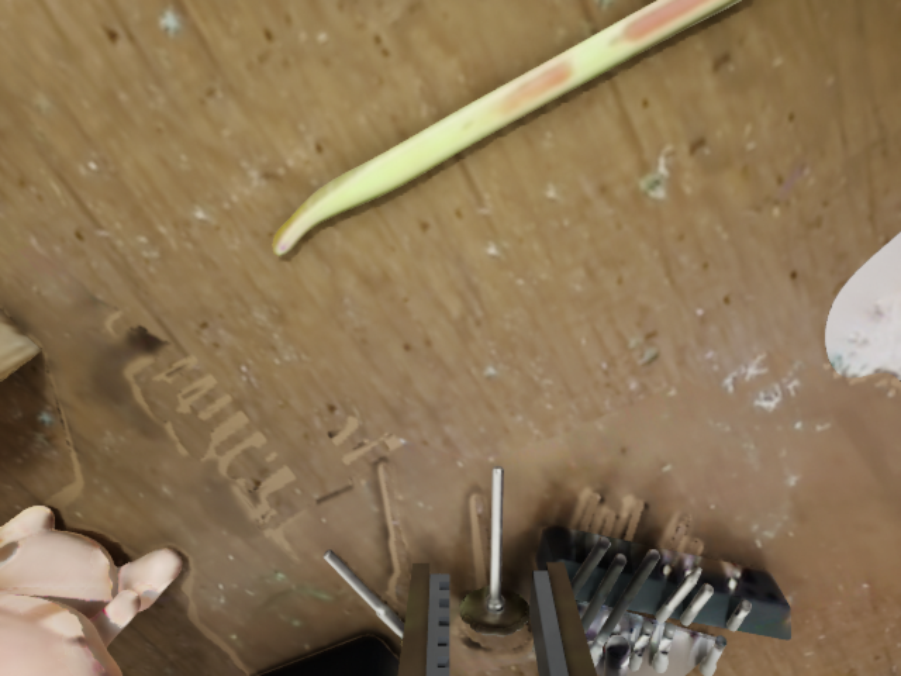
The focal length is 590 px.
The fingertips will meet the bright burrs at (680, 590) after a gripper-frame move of 46 mm to the right, 15 mm down and 14 mm forward.
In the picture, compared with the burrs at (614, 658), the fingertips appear higher.
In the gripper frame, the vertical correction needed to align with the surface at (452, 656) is 62 mm down.
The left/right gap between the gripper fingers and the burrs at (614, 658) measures 36 mm to the right.
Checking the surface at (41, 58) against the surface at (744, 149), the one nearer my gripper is the surface at (744, 149).
